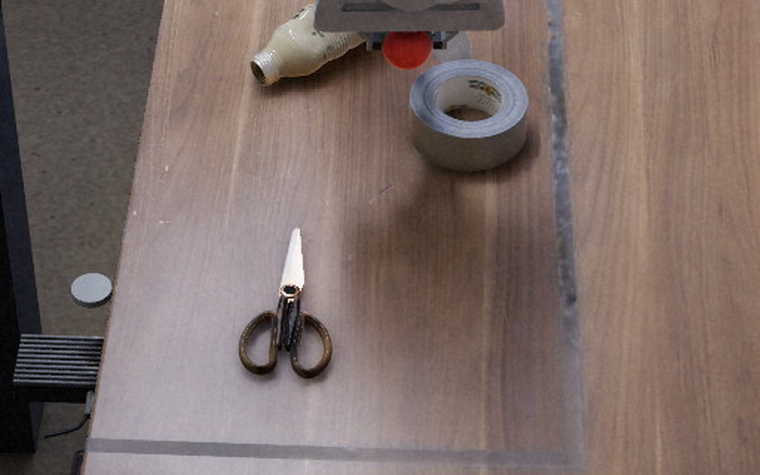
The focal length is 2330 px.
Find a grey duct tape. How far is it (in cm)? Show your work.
Position in the image: (472, 77)
Opposite edges: (420, 74), (514, 154)
Size in the image = sqrt((514 - 420)^2 + (154 - 74)^2) = 123 px
Real size ≈ 14.2 cm
Distance = focal length * real size / size in the image = 2330 * 14.2 / 123 = 269.0 cm
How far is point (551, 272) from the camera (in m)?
2.484
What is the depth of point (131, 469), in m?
2.281
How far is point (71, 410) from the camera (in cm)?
348.3
